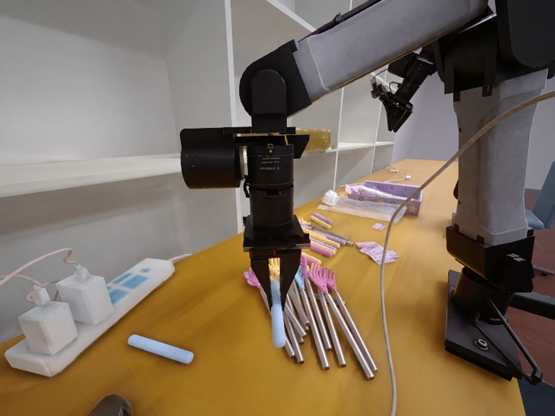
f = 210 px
Give me the depth of the silver rod @ (303,318). 325 mm
what depth is the white power strip @ (131,295) at 370 mm
How do the grey cable @ (394,406) and the white charger plug @ (85,287) compare, which is closer to the camera? the grey cable
Say which is nearer to the lens: the blue handle @ (280,330) or the spot at (508,302). the blue handle @ (280,330)
